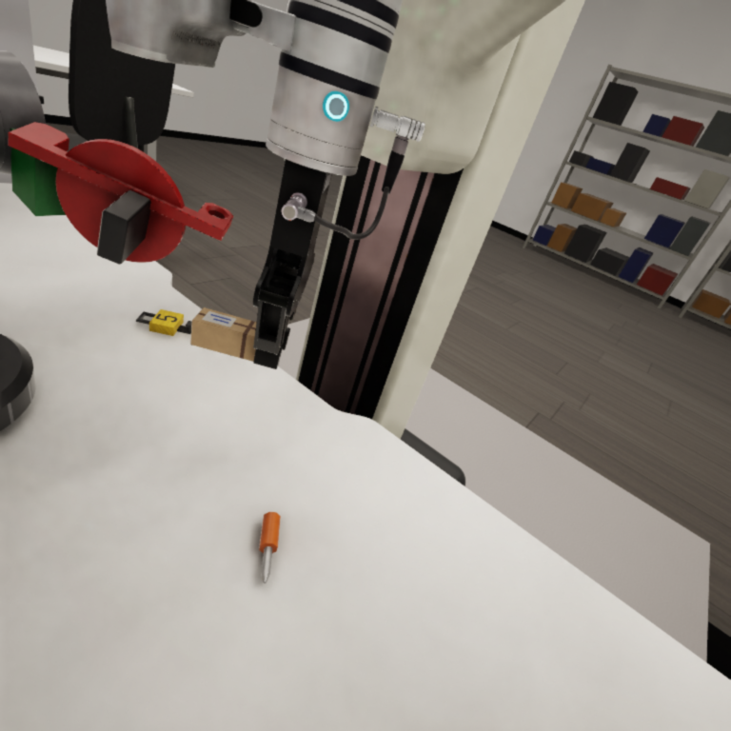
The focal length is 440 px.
<question>what is distance of the spot at pixel (63, 720) to the camera
Give it in mm.</question>
<answer>225 millimeters.</answer>
<question>what is distance of the orange pointed cylinder @ (268, 534) to the camera
Give it in mm.</question>
<answer>328 millimeters.</answer>
<question>what is distance of the parcel @ (210, 337) to the camera
Give it in mm.</question>
<answer>338 millimeters.</answer>
<question>what is distance of the spot at pixel (268, 503) to the camera
Give it in mm.</question>
<answer>367 millimeters.</answer>
